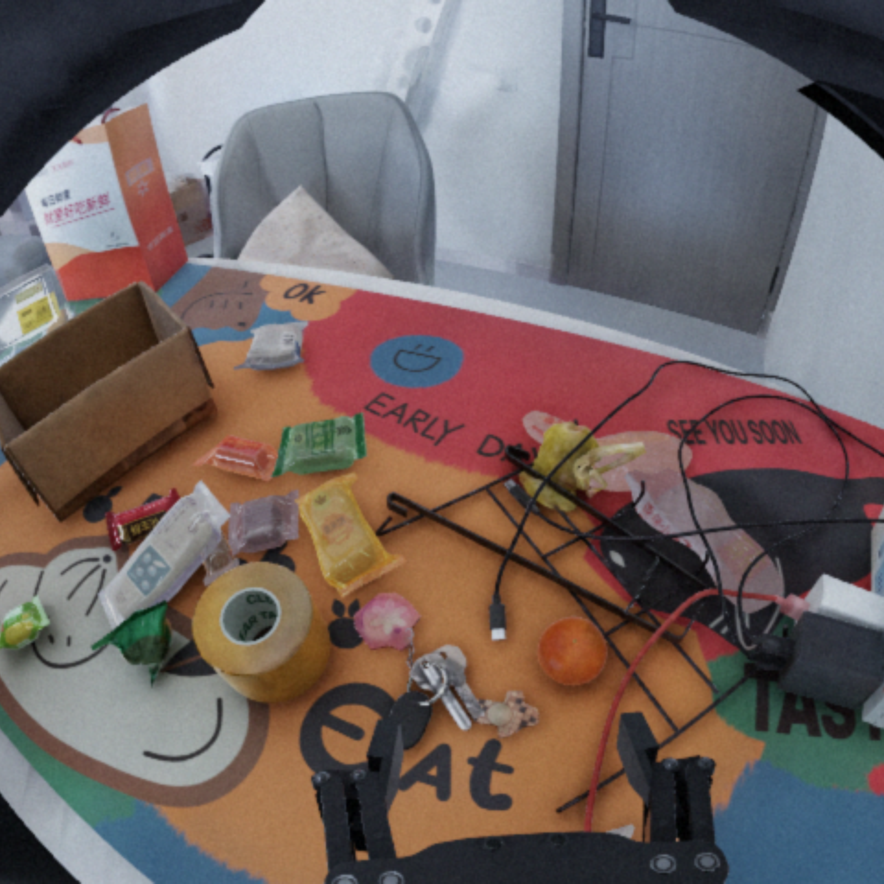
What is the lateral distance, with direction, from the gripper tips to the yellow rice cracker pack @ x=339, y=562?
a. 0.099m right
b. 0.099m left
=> b
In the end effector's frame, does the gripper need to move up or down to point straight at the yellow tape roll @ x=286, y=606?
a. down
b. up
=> a
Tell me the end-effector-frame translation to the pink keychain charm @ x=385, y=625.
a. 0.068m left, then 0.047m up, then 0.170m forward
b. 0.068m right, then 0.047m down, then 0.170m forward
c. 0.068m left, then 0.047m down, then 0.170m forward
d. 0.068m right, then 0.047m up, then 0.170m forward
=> c
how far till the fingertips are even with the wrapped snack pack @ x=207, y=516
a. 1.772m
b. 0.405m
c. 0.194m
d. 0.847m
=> c
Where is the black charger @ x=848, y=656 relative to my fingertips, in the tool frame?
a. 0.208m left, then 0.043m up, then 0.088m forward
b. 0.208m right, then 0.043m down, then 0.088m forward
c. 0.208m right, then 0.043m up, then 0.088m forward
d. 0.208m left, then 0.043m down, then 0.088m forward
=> b
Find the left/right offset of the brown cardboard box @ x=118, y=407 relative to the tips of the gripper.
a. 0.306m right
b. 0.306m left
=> b
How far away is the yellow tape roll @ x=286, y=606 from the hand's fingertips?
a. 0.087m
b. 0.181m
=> b
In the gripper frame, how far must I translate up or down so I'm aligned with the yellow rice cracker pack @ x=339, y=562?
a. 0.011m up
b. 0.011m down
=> b
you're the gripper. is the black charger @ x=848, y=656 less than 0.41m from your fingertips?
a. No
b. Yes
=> b
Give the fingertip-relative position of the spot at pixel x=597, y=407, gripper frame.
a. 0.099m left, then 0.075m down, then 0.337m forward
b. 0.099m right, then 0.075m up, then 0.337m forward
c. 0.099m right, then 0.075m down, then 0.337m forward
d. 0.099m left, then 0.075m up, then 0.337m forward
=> b
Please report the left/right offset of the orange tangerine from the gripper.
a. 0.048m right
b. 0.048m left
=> a
